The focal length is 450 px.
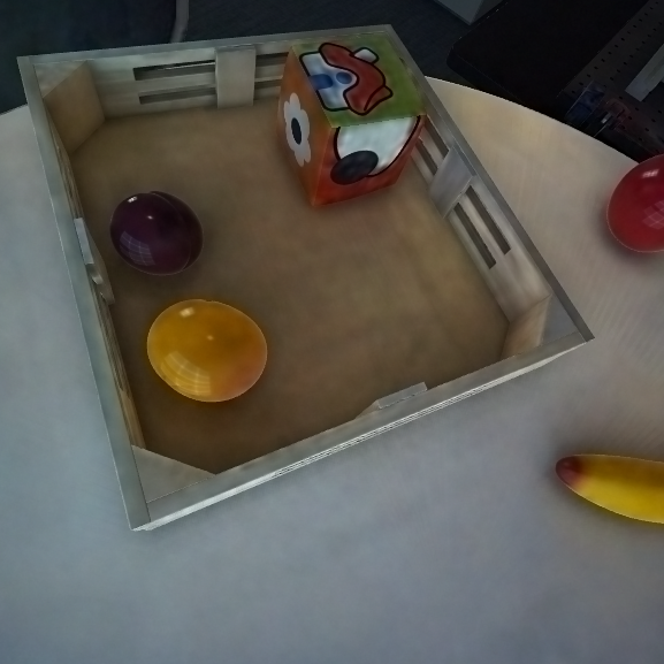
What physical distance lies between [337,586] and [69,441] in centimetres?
17.0

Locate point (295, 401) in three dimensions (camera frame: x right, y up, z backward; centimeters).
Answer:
(-2.3, -4.3, -28.0)

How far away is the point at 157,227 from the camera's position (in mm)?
251

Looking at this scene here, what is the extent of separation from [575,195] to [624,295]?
10.4 centimetres

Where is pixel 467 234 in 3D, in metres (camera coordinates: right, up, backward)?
(0.106, 0.077, -0.350)

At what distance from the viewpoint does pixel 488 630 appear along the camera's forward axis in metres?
0.26

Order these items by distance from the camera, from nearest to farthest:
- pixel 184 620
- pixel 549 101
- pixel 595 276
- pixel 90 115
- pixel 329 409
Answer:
pixel 184 620, pixel 329 409, pixel 90 115, pixel 595 276, pixel 549 101

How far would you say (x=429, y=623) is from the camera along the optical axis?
25.4 cm

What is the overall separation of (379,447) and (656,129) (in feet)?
1.93

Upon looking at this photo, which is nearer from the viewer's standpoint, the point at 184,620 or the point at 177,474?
the point at 177,474

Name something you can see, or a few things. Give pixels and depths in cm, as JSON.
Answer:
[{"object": "glossy yellow fruit", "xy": [219, 352], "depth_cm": 22.5}, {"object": "colorful plush cube", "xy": [333, 89], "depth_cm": 28.4}, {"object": "dark plum", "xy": [166, 238], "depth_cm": 25.5}]

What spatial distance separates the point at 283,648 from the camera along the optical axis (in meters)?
0.23

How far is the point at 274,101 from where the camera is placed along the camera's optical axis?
1.233ft

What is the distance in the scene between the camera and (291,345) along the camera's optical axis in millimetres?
294

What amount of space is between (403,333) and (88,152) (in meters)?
0.26

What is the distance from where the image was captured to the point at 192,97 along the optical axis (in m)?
0.35

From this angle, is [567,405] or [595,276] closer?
[567,405]

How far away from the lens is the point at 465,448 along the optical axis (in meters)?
0.30
